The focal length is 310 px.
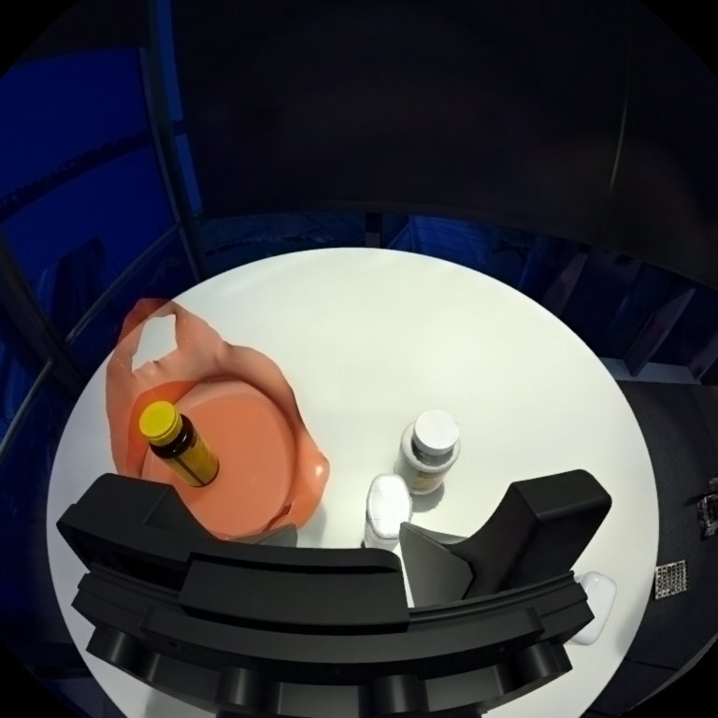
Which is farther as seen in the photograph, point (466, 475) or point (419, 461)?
point (466, 475)

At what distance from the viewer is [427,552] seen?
9.3 cm

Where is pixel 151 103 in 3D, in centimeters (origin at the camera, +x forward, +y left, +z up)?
(75.9, 83.2, 102.7)

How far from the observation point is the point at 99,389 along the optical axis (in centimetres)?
38.4

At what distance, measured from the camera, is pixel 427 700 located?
23 mm

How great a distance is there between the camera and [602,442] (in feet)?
1.096

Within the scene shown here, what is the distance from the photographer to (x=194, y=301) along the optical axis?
1.757ft

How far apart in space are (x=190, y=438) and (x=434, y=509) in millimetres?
250

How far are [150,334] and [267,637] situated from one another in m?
0.582

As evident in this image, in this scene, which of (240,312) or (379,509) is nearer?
(379,509)

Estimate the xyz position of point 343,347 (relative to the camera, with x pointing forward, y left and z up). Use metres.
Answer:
(0.453, 0.022, 0.017)

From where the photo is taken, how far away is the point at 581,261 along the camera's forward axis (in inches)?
46.49

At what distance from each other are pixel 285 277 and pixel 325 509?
441mm

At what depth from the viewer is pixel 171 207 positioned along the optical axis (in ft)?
4.101

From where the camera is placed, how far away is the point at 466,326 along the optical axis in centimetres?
49.1

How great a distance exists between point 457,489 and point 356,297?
35.6cm

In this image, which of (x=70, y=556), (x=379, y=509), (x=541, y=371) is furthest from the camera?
(x=541, y=371)

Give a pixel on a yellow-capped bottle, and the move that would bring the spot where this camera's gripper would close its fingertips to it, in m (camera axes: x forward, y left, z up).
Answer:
[185,447], offset (0.103, 0.152, 0.007)
